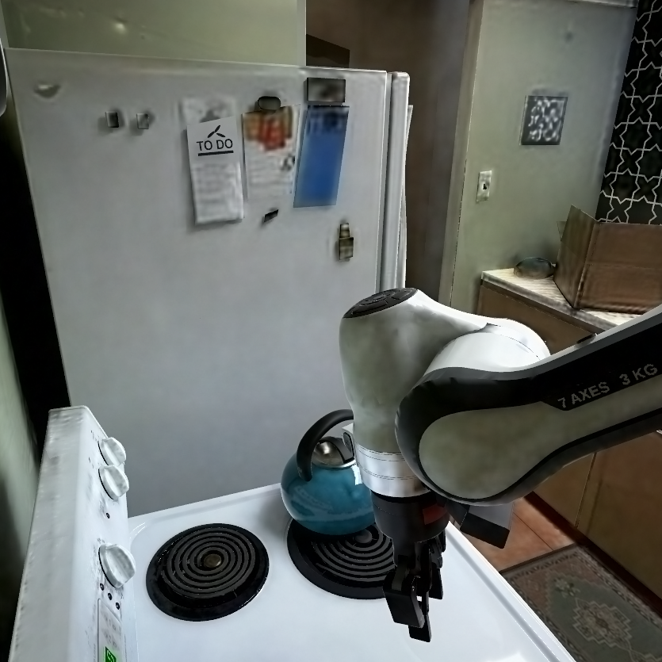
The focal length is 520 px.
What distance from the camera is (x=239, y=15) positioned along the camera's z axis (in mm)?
1691

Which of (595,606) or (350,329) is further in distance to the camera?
(595,606)

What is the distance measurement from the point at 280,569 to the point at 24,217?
1.133m

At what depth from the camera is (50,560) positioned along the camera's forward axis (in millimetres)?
527

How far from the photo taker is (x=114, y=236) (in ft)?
3.099

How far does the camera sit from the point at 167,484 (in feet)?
3.855

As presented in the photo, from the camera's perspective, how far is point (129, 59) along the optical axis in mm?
857

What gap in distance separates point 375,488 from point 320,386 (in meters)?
0.770

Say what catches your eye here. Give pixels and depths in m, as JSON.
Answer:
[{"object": "cabinet door", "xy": [653, 498], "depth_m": 1.759}, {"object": "brown cardboard box", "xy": [616, 268], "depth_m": 1.864}, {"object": "teal blue kettle", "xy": [301, 487], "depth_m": 0.872}]

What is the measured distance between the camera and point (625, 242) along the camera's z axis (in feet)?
5.953

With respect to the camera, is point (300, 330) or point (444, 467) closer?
point (444, 467)

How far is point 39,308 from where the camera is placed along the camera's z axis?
1.393 meters

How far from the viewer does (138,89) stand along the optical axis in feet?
2.879

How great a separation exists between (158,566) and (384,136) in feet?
3.011

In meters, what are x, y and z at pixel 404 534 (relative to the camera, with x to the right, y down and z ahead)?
(0.069, 0.191, 0.489)

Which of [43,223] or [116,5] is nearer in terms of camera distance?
[43,223]

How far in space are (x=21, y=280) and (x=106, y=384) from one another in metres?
0.374

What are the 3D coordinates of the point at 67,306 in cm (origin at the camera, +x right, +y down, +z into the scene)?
(-49.4, -4.6, 95.5)
